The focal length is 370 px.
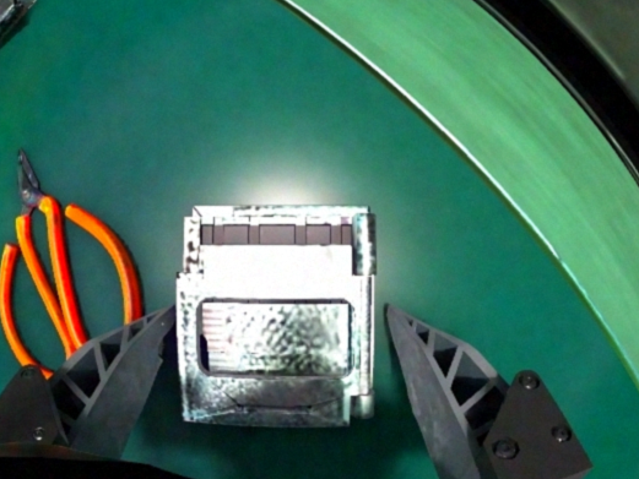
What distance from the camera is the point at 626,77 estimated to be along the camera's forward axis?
0.444ft

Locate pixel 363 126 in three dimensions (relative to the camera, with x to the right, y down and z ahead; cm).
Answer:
(2.0, -5.0, 15.7)

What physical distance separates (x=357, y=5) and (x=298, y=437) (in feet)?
0.69

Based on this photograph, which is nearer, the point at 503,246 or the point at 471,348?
the point at 471,348

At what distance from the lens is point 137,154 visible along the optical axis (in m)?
0.15

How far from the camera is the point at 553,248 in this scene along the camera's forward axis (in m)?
0.16

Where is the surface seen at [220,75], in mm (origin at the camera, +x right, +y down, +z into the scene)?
(-46, -77, 156)

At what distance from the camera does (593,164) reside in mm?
164

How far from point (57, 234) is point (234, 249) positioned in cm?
9.0

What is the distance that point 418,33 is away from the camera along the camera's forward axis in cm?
16.5

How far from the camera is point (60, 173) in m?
0.15

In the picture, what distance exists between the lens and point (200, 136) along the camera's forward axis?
0.15 metres

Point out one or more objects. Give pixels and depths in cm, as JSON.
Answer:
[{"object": "orange handled scissors", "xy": [28, 186], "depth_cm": 14.2}]

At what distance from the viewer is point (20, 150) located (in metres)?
0.15

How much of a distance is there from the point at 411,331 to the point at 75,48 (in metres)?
0.22

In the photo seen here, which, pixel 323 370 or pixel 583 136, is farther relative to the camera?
pixel 583 136

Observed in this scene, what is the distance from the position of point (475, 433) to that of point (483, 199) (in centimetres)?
11.3

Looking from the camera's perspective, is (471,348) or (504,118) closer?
(471,348)
